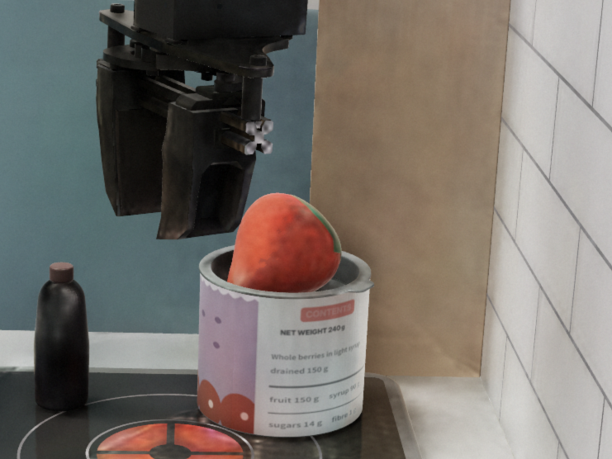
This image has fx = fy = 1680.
The dark bottle near (59, 372) — depth?

62.2 cm

Compute the depth of the can near (316, 377) in camera coordinates.

60.9 cm

Camera-wise, point (158, 257) or point (263, 241), which is closer?

point (263, 241)

From where the camera is, is point (226, 8) the more distant one compared to point (16, 371)? Return a boolean.

false

Roughly how far is the dark bottle near (59, 372) from the can near (316, 377) in the actual scene?

9.6 cm

From where the camera is, is point (536, 395) the more distant one compared to point (484, 364)? Return a boolean.

false

i need the depth for point (401, 34)

64.8 cm

